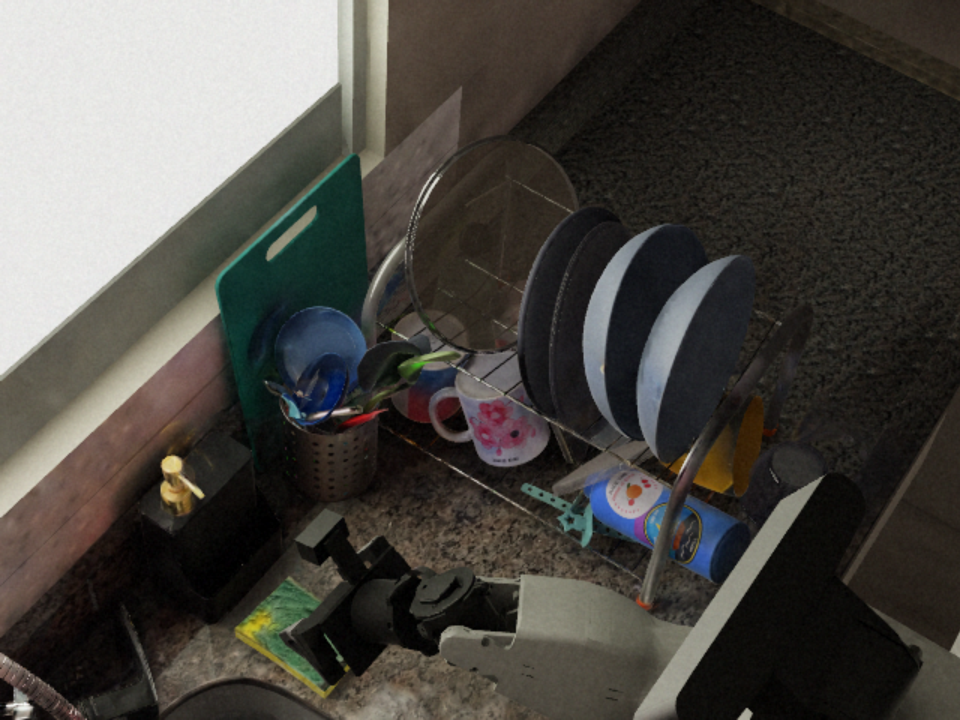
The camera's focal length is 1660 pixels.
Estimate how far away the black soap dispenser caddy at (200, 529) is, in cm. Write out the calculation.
Real size ≈ 15.1 cm
Edge pixels: (151, 582), (253, 473)
Size in pixels = √((253 - 151)² + (582 - 473)²) = 149 px
Depth = focal length · real size / size in pixels = 1660 · 15.1 / 149 = 168.2 cm
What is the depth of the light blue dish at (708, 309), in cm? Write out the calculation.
Real size ≈ 19.2 cm
Edge pixels: (651, 451), (729, 256)
Size in pixels = √((729 - 651)² + (451 - 256)²) = 210 px
Depth = focal length · real size / size in pixels = 1660 · 19.2 / 210 = 151.8 cm
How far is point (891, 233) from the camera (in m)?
2.057
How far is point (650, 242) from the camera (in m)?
1.599
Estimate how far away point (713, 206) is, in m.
2.053
